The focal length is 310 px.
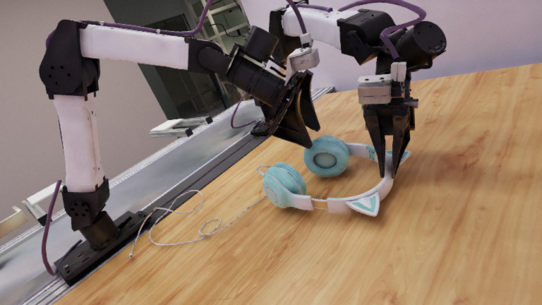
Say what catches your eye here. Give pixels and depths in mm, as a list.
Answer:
- white headphone cable (131,255): 615 mm

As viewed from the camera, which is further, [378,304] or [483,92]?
[483,92]

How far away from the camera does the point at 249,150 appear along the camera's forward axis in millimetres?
927

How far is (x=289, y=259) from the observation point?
456 millimetres

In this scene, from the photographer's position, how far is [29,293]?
64.7cm

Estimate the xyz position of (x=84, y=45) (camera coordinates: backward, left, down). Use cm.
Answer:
(-52.0, 31.7, -18.2)

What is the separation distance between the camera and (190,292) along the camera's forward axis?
0.473 metres

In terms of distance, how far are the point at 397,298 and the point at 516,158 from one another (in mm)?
307

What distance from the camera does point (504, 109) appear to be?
60.1cm

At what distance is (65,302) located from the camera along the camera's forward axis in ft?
1.891

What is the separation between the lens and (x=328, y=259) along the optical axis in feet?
1.404

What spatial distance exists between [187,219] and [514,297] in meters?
0.577

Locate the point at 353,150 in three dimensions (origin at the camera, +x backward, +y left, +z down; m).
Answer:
(-0.610, -0.164, -0.005)

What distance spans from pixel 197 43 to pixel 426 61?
37.5 cm

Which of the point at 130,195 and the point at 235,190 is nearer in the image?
the point at 235,190

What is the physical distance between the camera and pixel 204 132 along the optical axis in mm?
1323

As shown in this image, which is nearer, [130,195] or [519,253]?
[519,253]

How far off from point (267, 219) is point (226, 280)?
138mm
